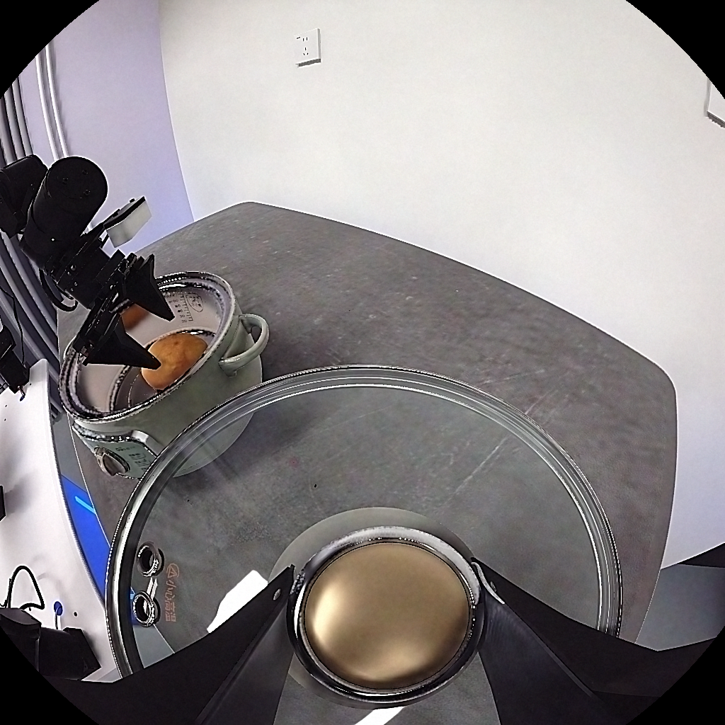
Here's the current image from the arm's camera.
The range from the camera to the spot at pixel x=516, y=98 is 13.1 in.
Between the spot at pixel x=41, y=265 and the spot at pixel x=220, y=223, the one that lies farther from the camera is the spot at pixel x=220, y=223.
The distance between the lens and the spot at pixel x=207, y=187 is 44.8 in.
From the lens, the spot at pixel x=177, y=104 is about 34.9 in away.
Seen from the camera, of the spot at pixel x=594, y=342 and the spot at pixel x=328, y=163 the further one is the spot at pixel x=328, y=163.
